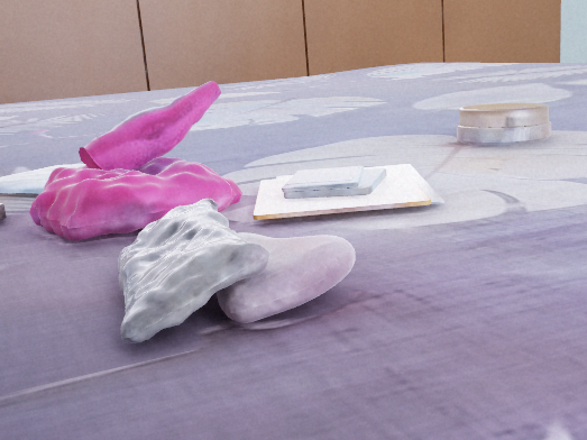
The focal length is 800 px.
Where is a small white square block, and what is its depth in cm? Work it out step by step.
Location: (350, 195)
Endpoints: (257, 197), (416, 183)
Apparent size = sqrt((416 - 257)^2 + (197 - 183)^2) = 160 px
Physical size: about 9.2 cm
Distance from the camera = focal length * physical size / apparent size = 800 * 9.2 / 160 = 46.0 cm
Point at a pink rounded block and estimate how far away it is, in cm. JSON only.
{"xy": [302, 260], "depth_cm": 26.1}
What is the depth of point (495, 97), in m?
1.033
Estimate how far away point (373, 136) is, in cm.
74.7
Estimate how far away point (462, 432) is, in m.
0.183
